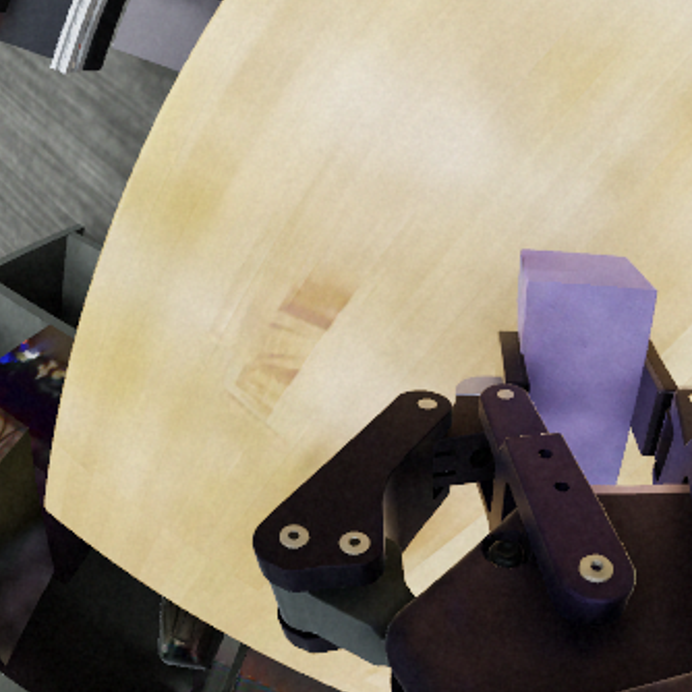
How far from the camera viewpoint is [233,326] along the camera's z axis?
10.19 inches

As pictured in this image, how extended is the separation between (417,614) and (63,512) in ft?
1.431

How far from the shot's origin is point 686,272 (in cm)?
18.6

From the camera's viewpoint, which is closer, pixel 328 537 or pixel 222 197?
pixel 328 537

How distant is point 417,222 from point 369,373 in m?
0.079

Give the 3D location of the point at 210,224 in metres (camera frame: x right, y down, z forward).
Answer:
(-0.067, -0.058, 0.237)

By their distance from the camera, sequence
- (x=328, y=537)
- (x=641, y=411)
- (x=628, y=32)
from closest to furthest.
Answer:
(x=328, y=537) → (x=641, y=411) → (x=628, y=32)

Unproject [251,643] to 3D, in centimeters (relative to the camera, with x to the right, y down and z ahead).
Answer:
(-9.8, 26.9, 40.9)

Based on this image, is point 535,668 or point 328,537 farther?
point 328,537

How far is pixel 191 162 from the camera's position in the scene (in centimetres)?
22.6

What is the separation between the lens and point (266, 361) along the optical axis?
0.263 m

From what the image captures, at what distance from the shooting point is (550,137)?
0.181m

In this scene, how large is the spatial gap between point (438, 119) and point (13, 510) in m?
0.884

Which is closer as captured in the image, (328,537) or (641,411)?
(328,537)

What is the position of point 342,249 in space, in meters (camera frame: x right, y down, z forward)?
(-0.002, -0.043, 0.226)

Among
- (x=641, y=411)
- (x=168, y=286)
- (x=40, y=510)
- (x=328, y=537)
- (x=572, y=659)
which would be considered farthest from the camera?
(x=40, y=510)

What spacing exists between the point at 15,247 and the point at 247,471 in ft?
5.859

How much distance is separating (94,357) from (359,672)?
0.340m

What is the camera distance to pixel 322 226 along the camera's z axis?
224 millimetres

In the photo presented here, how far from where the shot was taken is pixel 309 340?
25.1 cm

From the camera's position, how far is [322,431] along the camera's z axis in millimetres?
274

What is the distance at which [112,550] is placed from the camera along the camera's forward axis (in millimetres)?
396

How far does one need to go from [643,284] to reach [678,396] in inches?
1.36
